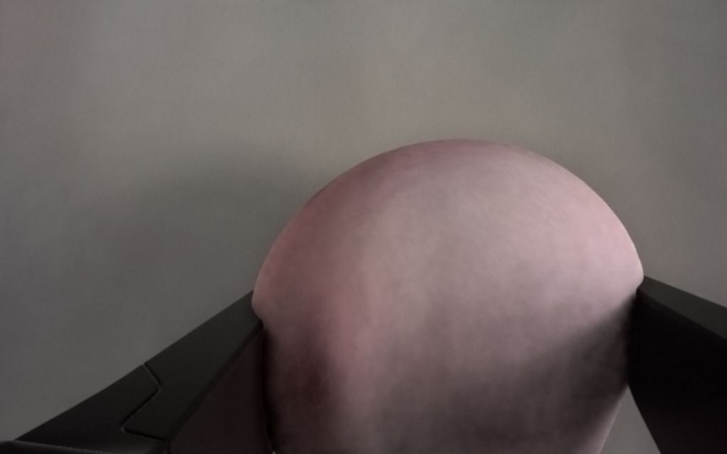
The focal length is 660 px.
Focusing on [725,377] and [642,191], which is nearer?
[725,377]

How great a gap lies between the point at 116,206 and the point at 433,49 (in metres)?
0.092

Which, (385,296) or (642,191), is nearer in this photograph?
(385,296)

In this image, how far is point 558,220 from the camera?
9.3cm

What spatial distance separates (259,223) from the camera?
0.550 feet

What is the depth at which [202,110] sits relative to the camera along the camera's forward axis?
6.87 inches

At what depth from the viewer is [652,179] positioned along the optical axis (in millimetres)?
167

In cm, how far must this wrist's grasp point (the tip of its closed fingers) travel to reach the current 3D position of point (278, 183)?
7.1

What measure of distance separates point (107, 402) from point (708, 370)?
71 mm

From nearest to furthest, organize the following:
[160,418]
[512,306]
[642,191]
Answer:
1. [160,418]
2. [512,306]
3. [642,191]

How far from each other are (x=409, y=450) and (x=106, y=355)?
103 millimetres

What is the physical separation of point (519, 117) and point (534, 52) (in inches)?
0.74

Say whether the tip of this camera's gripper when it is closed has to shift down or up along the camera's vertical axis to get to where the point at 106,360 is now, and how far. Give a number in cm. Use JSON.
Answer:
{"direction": "down", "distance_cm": 1.8}

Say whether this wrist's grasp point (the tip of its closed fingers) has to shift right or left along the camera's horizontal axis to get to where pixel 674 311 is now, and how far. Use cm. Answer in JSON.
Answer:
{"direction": "right", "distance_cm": 3.0}

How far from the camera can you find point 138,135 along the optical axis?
0.570 feet

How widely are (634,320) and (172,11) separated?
143 millimetres

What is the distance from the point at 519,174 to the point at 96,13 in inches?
5.41

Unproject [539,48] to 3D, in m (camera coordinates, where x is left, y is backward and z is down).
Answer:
(-0.047, -0.176, -0.047)

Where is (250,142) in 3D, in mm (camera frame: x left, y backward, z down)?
(29, -172, -22)

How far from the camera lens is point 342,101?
174 mm

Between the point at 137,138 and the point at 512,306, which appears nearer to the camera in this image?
the point at 512,306

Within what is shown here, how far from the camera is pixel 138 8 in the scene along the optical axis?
7.14 inches

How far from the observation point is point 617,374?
100 mm

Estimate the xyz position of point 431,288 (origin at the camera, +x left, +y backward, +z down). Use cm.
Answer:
(-0.8, -8.3, 0.8)

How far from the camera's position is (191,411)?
6.7 centimetres

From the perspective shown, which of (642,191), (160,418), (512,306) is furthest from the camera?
(642,191)

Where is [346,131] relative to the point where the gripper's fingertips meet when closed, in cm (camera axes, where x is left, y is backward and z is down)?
(1.7, -5.9, -3.9)
